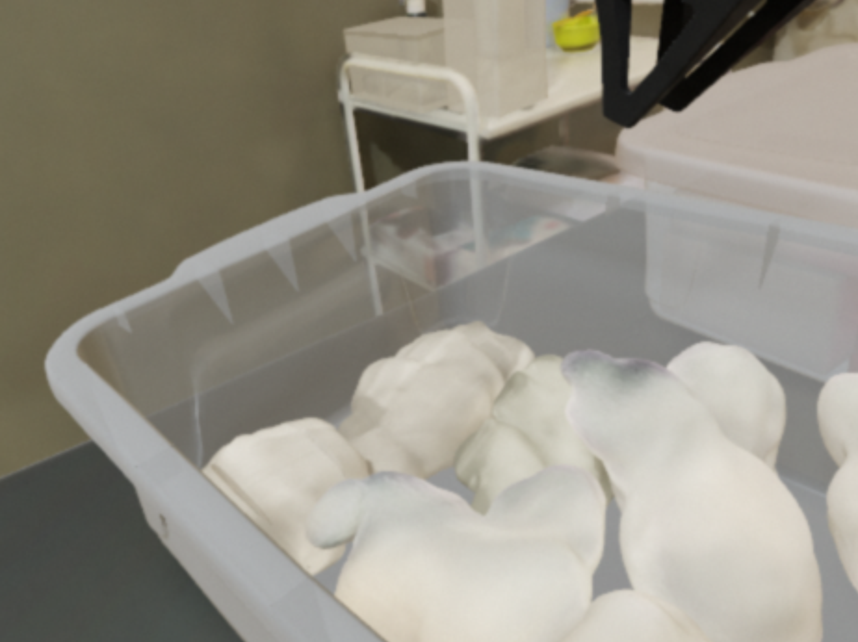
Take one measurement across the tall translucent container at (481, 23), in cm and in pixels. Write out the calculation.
Real size ≈ 14.1 cm
Opposite edges: (444, 39), (545, 35)
Size in the image = √((545 − 444)² + (39 − 35)²) = 101 px
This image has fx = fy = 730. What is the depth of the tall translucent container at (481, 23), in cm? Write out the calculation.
Distance from the camera = focal length × real size ÷ size in the image = 730 × 14.1 ÷ 101 = 101.9 cm
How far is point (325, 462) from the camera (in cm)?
32.2
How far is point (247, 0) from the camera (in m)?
1.158
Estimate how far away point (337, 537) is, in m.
0.248
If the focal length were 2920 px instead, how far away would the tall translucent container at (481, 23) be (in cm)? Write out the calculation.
Distance from the camera = focal length × real size ÷ size in the image = 2920 × 14.1 ÷ 101 = 407.6 cm
